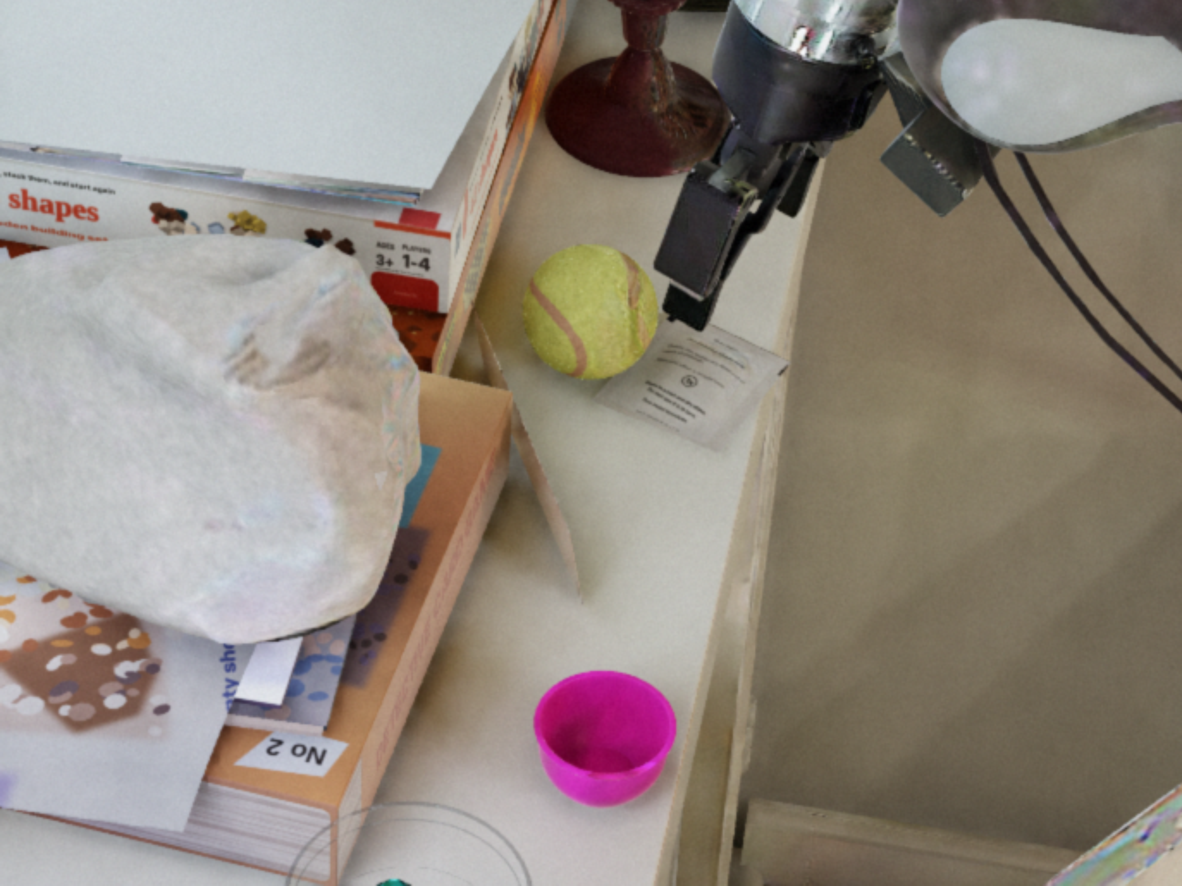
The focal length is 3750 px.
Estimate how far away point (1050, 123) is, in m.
1.44
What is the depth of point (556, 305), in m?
1.73
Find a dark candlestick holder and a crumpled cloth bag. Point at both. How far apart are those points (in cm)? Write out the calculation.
Dark candlestick holder: at (640, 119), depth ≈ 189.0 cm
Crumpled cloth bag: at (246, 386), depth ≈ 146.3 cm
Gap across the image ≈ 17.2 cm
Depth gap = 189.0 − 146.3 = 42.7 cm
Total distance = √(gap across the image² + depth gap²) = √(17.2² + 42.7²) = 46.0 cm
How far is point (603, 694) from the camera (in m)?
1.59
